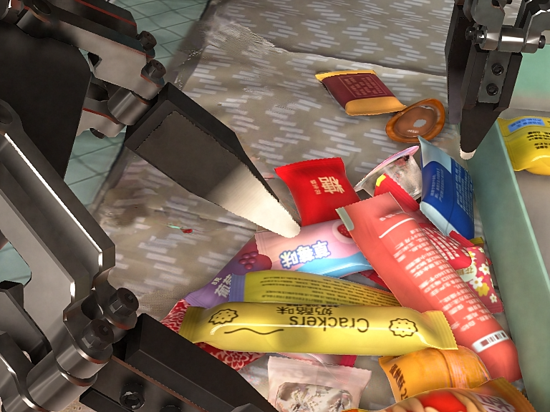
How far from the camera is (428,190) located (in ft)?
1.71

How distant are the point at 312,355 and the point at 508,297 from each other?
0.368 feet

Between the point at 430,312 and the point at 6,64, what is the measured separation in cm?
28.8

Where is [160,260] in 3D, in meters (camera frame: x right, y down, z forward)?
(-0.060, 0.028, 0.495)

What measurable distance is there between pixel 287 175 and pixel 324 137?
74 mm

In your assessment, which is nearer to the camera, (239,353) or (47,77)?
(47,77)

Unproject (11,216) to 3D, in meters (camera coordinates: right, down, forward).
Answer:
(-0.048, 0.002, 0.174)

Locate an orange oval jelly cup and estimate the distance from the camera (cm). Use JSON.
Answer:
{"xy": [424, 120], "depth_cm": 60.9}

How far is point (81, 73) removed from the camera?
0.24 metres

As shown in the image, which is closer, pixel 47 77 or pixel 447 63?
pixel 47 77

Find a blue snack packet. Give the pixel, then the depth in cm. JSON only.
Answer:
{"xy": [445, 179], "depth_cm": 53.4}

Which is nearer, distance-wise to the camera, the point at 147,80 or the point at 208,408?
the point at 208,408

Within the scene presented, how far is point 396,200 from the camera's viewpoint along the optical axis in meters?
0.50

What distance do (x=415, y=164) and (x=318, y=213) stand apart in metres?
0.07

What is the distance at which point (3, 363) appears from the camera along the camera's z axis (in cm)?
18.2

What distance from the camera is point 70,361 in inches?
6.84

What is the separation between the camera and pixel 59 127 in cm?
21.5

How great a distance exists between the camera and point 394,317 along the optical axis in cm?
43.4

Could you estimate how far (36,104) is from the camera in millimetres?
214
